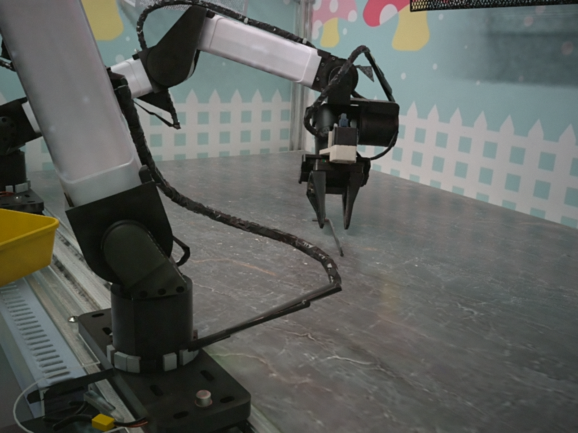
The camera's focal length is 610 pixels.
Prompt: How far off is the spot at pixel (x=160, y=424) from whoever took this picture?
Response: about 40.6 centimetres

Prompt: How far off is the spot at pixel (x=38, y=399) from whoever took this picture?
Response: about 47.8 centimetres

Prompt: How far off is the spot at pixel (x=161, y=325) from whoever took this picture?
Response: about 46.2 centimetres

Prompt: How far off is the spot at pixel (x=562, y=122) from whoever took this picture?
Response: about 103.4 centimetres

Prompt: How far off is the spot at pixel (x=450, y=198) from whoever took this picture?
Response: about 114.0 centimetres

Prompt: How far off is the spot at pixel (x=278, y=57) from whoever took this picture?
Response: about 91.3 centimetres

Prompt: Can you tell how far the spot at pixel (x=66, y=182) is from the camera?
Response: about 41.2 centimetres

